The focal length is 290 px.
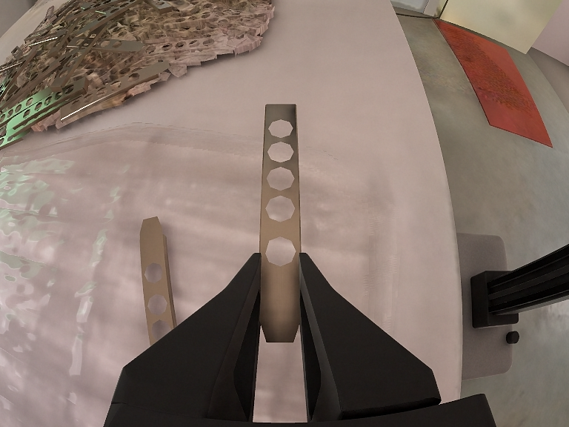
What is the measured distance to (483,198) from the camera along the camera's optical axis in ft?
3.53

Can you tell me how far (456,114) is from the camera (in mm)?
1279

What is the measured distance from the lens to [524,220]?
102.9 cm

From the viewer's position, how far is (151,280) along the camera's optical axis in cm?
16.2

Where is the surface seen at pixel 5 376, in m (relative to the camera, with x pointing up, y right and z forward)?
(-0.124, -0.213, 0.124)

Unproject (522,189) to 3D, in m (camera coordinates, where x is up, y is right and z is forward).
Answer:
(0.118, 1.167, 1.098)

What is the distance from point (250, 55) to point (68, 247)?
0.769 ft

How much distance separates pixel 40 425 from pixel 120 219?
0.552 ft

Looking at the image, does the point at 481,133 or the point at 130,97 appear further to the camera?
the point at 481,133

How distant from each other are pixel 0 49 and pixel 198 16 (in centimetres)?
56.9

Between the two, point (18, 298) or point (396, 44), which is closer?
point (18, 298)

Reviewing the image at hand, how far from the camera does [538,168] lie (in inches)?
45.48

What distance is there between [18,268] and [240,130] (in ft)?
0.70

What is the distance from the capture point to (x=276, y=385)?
0.457 feet

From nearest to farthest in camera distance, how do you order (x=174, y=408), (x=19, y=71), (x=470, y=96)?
(x=174, y=408) < (x=19, y=71) < (x=470, y=96)

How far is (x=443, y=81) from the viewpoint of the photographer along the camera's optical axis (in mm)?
1388

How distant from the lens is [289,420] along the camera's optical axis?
130 millimetres
